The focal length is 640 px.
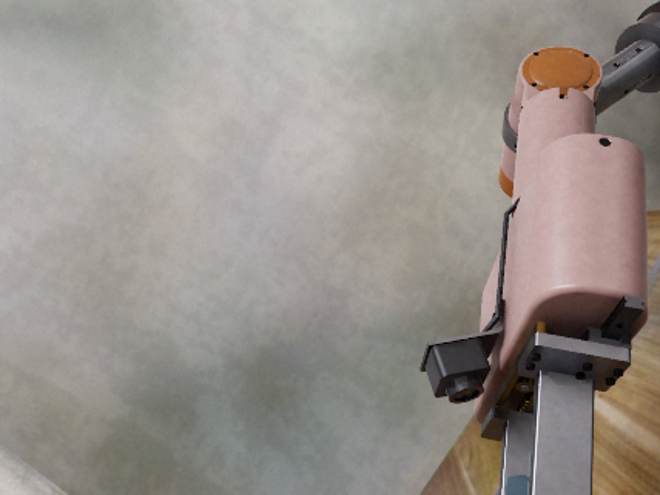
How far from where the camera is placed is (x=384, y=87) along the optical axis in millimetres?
990

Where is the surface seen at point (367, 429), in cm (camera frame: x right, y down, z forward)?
(5.9, 29.2, 98.6)

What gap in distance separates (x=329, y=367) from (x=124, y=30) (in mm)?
587

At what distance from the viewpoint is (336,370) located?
3.240 feet

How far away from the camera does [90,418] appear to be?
992 mm

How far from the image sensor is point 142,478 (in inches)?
39.00

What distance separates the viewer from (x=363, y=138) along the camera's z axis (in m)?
0.990

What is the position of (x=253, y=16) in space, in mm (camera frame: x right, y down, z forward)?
(-113, -328, 993)

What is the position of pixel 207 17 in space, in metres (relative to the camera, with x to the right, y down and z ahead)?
(-0.181, -0.327, 0.994)

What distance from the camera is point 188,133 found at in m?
0.993

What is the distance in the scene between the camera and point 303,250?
3.247ft

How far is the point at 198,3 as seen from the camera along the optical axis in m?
0.994

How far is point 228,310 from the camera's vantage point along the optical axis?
991mm
